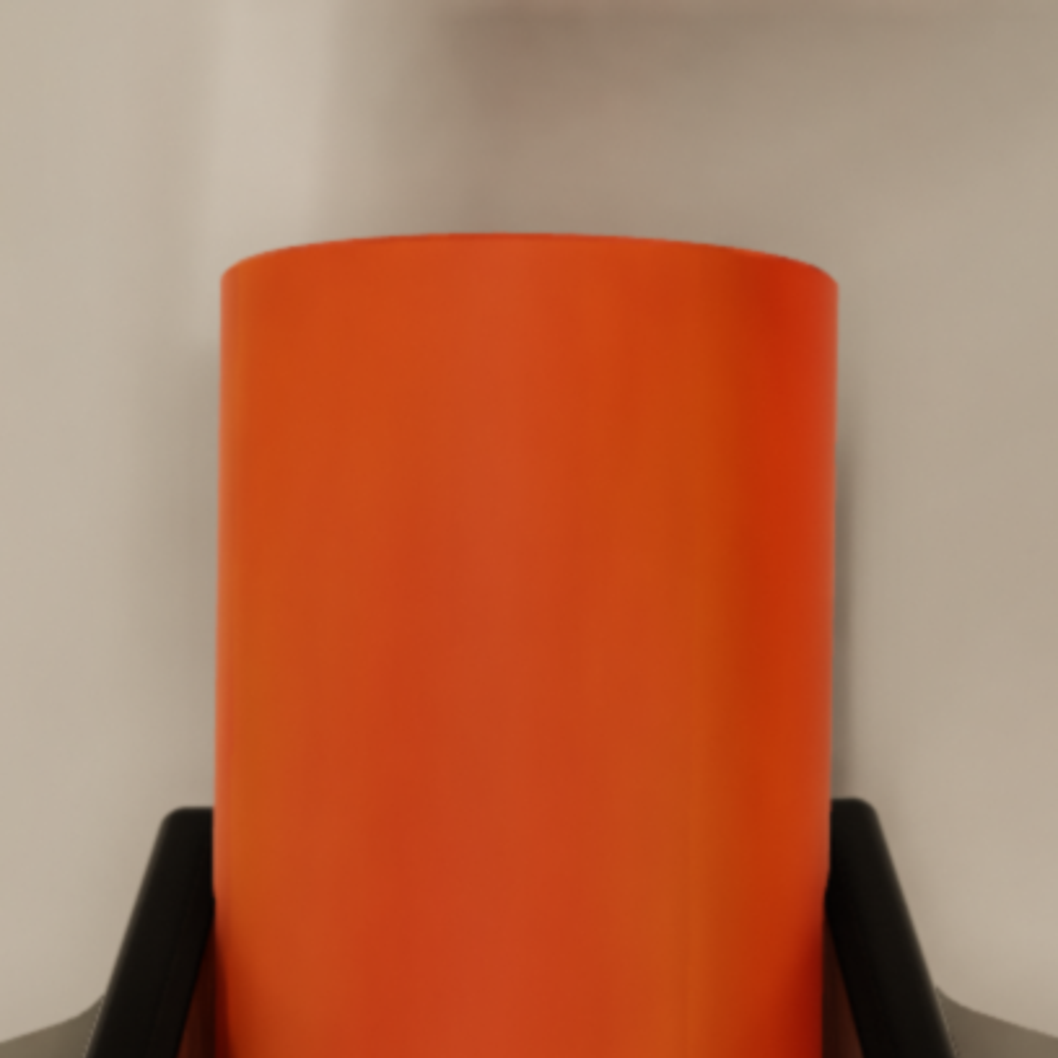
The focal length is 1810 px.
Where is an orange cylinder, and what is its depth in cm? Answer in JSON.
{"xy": [418, 634], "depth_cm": 11.3}
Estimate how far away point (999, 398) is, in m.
0.17
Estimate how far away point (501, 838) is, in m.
0.11
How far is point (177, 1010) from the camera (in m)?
0.12
